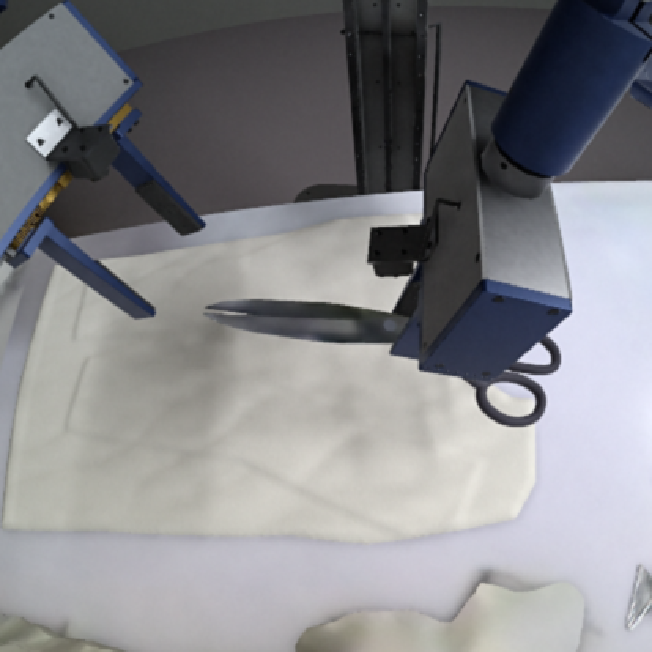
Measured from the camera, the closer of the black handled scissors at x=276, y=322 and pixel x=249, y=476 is the black handled scissors at x=276, y=322.
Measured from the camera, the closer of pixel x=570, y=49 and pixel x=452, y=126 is pixel x=570, y=49.
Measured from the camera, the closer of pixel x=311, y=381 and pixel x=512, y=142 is pixel x=512, y=142.
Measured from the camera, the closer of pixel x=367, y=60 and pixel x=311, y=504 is pixel x=311, y=504.
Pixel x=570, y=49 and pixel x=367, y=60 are 75.3cm apart.
